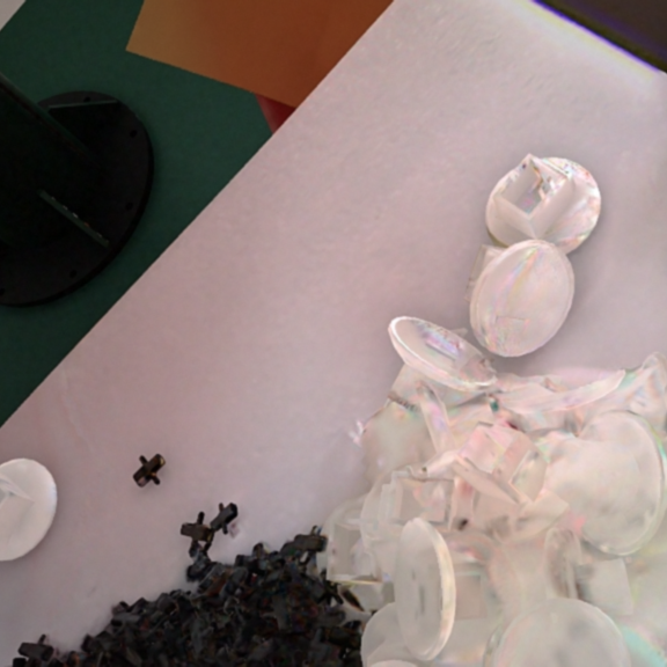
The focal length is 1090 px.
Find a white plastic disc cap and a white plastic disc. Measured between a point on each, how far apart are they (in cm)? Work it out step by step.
White plastic disc cap: pixel (569, 207), depth ≈ 31.1 cm
White plastic disc: pixel (16, 497), depth ≈ 33.3 cm
Offset across the image ≈ 18.7 cm
Depth offset = 33.3 - 31.1 = 2.2 cm
Total distance = √(offset across the image² + depth offset²) = √(18.7² + 2.2²) = 18.8 cm
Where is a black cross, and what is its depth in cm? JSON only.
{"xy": [151, 473], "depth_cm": 33.2}
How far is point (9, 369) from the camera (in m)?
1.07
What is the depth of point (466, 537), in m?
0.27
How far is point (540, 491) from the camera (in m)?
0.26
